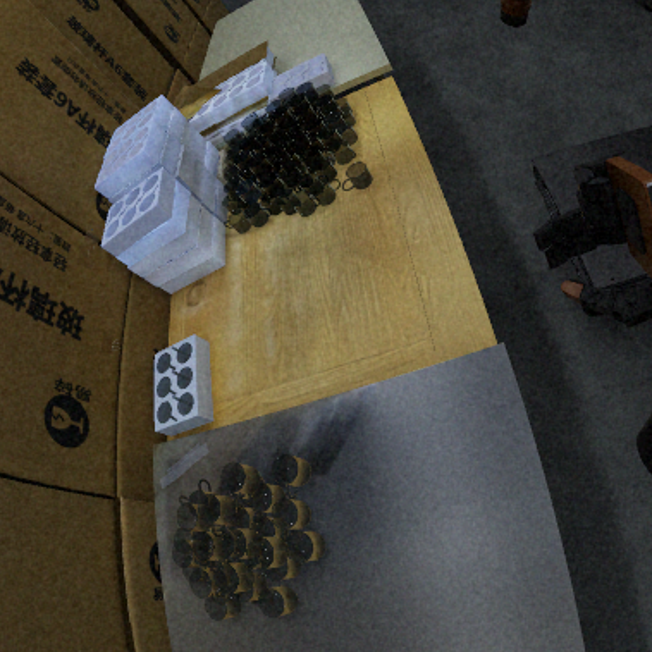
In camera coordinates, the white foam tray @ (147, 198) has a depth of 100.2 cm.
For the point at (110, 239) versus the point at (455, 618), closer to the camera is the point at (455, 618).
The point at (651, 429) has a depth from the camera of 24.6 cm.
Along the camera's viewing axis, the point at (387, 172) is 104.2 cm out.
Relative to the camera, the point at (570, 559) sits at a depth of 107.3 cm.
Between the white foam tray @ (147, 198) and the point at (159, 523), the distance is 77.0 cm.
The range from the camera to the point at (159, 523) is 87.4 cm.
